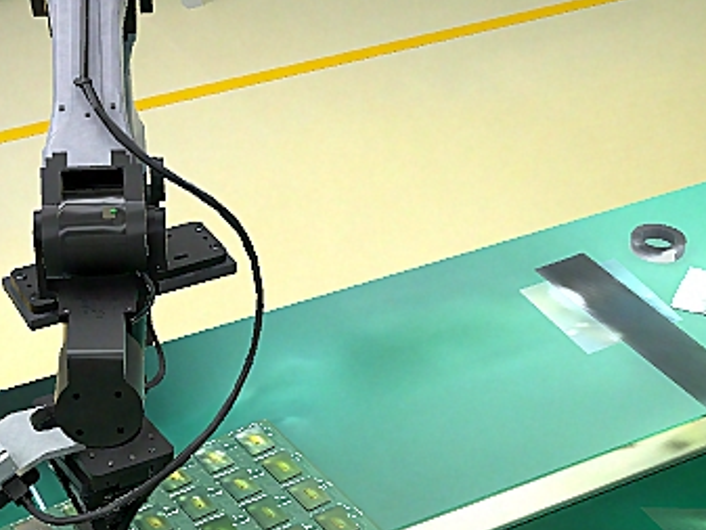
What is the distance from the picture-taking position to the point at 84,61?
3.353 ft

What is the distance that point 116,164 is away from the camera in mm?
1000

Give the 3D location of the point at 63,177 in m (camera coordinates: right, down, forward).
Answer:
(-0.190, -0.058, 1.004)

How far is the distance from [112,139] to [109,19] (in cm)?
9.3

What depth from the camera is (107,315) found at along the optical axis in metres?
0.982

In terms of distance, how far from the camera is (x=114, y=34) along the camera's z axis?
1.044m

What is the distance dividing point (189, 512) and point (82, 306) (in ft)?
0.850

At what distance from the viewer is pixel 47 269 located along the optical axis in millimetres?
989

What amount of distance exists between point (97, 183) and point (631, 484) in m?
0.511

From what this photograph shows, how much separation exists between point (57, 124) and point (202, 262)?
0.464 m

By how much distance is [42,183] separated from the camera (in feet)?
3.248

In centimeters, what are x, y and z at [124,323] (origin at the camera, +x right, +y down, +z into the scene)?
(-14.8, 3.8, 99.0)

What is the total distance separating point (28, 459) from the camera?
3.411 feet

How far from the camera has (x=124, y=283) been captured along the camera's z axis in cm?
101.7

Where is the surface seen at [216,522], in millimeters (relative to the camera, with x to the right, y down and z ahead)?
(-105, 199, 1175)

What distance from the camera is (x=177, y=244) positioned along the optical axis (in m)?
1.485

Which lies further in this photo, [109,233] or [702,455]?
[702,455]

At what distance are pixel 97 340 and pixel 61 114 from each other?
0.529ft

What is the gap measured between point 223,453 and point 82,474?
19.7 cm
